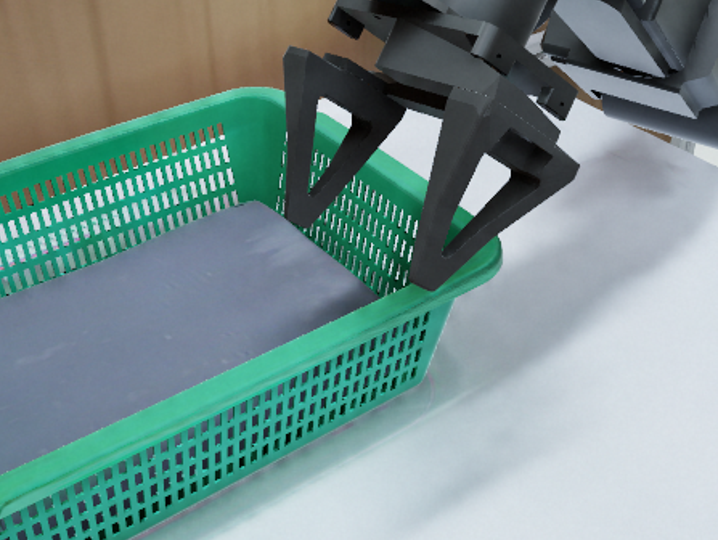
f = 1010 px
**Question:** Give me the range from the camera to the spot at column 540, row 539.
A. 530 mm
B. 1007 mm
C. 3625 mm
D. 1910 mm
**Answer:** A

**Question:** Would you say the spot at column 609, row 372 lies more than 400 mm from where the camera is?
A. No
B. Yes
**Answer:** B

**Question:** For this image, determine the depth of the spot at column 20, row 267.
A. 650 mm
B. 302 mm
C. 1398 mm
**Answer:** A

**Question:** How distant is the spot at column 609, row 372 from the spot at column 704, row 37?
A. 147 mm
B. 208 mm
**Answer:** B

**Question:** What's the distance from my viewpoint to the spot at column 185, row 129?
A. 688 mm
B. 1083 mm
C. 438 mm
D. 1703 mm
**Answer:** A

